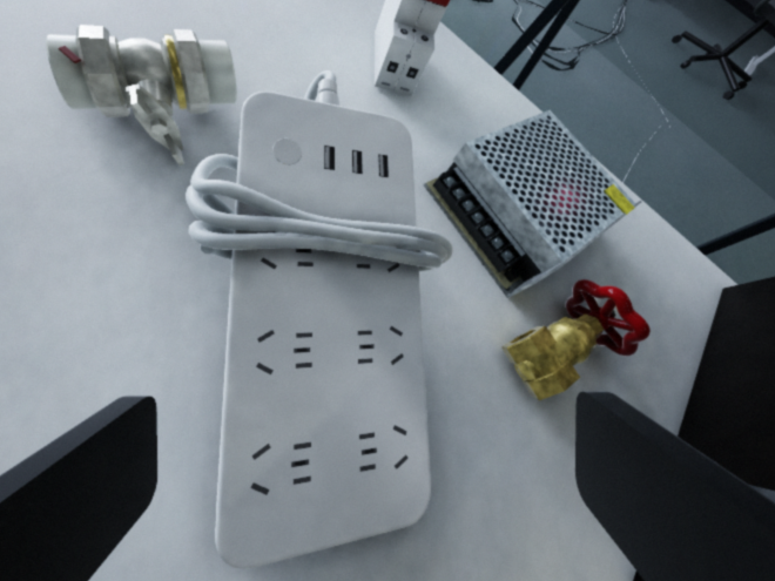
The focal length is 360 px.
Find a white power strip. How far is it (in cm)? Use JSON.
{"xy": [344, 336], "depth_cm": 15.3}
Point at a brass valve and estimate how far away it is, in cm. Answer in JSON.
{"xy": [552, 350], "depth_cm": 20.5}
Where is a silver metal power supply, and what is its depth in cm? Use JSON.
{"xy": [512, 175], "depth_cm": 24.3}
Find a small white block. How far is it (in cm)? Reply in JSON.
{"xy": [403, 68], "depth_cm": 29.0}
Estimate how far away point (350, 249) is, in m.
0.15
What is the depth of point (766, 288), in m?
0.29
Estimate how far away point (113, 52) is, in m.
0.19
